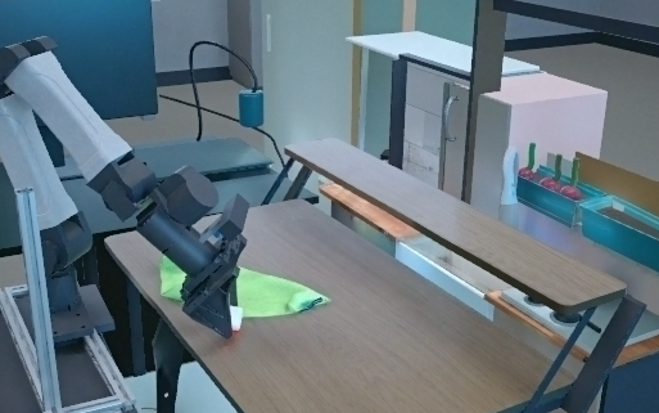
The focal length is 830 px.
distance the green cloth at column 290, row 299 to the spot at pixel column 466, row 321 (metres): 0.3
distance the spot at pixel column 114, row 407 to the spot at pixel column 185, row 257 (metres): 0.2
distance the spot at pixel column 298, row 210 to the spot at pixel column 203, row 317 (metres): 0.6
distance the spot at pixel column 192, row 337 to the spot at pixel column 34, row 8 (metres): 1.1
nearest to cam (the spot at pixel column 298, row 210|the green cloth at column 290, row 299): green cloth at column 290, row 299
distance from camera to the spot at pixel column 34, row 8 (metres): 2.0
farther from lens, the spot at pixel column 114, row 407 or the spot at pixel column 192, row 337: spot at pixel column 192, row 337
